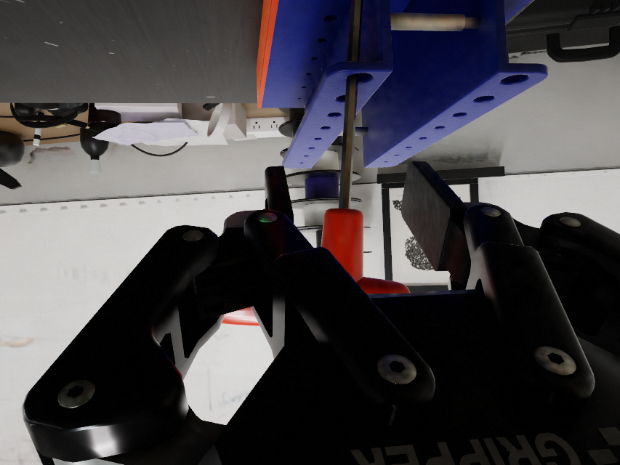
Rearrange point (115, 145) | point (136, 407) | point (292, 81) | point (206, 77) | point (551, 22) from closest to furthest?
point (136, 407), point (292, 81), point (206, 77), point (551, 22), point (115, 145)

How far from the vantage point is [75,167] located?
1504 millimetres

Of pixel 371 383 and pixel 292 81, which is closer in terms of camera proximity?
pixel 371 383

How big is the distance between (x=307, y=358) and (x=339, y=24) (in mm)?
198

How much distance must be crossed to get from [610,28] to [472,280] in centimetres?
136.3

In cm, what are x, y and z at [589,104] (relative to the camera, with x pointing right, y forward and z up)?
(75.9, 129.9, 34.9)

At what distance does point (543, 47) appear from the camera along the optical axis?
1261 millimetres

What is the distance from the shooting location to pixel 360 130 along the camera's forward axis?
1.149ft

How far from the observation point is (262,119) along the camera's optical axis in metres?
1.303

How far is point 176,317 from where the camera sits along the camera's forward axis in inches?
3.78

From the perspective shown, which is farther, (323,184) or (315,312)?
(323,184)

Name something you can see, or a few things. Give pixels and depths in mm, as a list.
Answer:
- filament spool (331, 182): 1160 mm
- pale lavender sheet (139, 130): 1070 mm

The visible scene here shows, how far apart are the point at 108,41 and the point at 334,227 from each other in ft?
0.754

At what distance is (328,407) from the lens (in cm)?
7.2

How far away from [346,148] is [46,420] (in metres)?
0.136

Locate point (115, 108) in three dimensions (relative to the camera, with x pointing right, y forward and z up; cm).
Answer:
(-42.8, 99.5, 27.2)

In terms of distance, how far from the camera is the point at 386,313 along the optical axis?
0.091 meters

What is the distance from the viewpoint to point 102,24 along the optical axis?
10.98 inches
